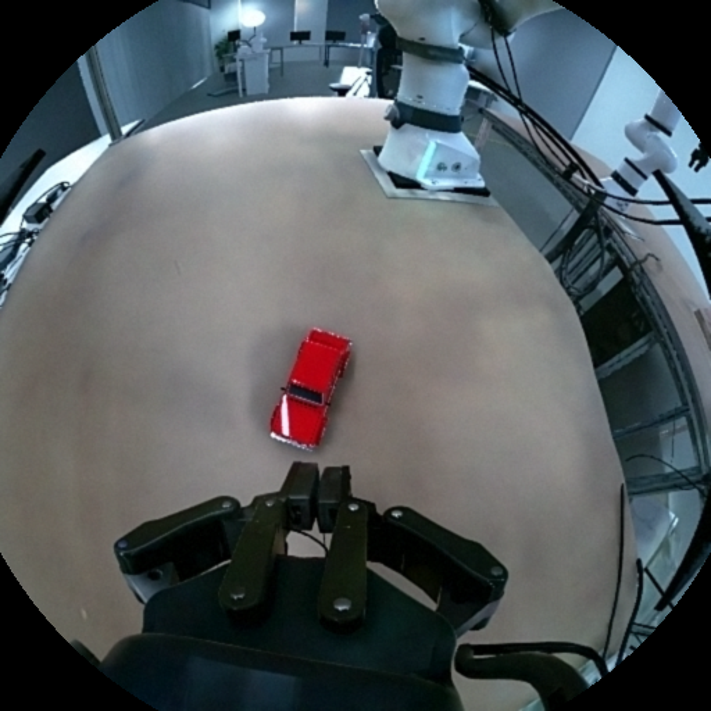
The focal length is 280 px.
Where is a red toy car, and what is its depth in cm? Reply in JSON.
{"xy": [304, 410], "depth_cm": 23.1}
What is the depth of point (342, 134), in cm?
53.7
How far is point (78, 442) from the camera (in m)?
0.206
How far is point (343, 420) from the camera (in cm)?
25.9
